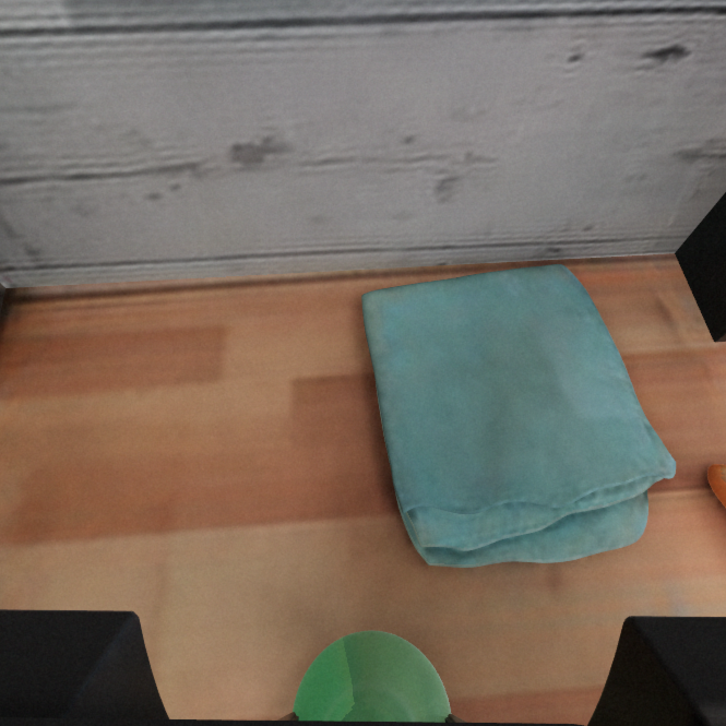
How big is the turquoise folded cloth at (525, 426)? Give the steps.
Actual span ≈ 12.3 cm
Endpoints: (497, 270), (550, 563)
Span in the image = sqrt((550 - 497)^2 + (563 - 270)^2) = 298 px
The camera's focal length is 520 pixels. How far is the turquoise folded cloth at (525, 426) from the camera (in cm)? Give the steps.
Distance = focal length * actual span / span in the image = 520 * 12.3 / 298 = 21.5 cm
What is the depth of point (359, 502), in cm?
19.9
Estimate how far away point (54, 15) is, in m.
0.142
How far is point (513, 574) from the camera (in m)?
0.187
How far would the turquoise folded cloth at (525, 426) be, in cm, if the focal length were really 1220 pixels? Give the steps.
Distance = focal length * actual span / span in the image = 1220 * 12.3 / 298 = 50.4 cm
